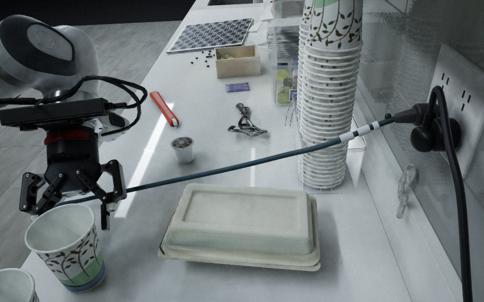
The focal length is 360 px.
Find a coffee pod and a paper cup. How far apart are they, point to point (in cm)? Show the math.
Coffee pod: at (185, 153), depth: about 76.6 cm
Paper cup: at (329, 32), depth: about 52.4 cm
Gap in the image plane: about 30.6 cm
Depth gap = 76.6 - 52.4 = 24.2 cm
Total distance = sqrt(gap in the image plane^2 + depth gap^2) = sqrt(30.6^2 + 24.2^2) = 39.0 cm
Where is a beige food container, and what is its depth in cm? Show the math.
Position in the image: (209, 209)
Edge pixels: (170, 220), (318, 231)
Size in the image = sqrt((318 - 170)^2 + (231 - 220)^2) = 148 px
Physical size: about 22.2 cm
Depth = focal length * physical size / size in the image = 360 * 22.2 / 148 = 54.0 cm
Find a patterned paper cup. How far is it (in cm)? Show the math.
Position in the image: (58, 247)
Edge pixels: (45, 212), (104, 276)
Size in the image = sqrt((104 - 45)^2 + (276 - 212)^2) = 87 px
Physical size: about 13.1 cm
Depth = focal length * physical size / size in the image = 360 * 13.1 / 87 = 54.2 cm
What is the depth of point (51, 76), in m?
0.53
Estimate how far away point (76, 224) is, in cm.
54.1
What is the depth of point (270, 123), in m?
0.90
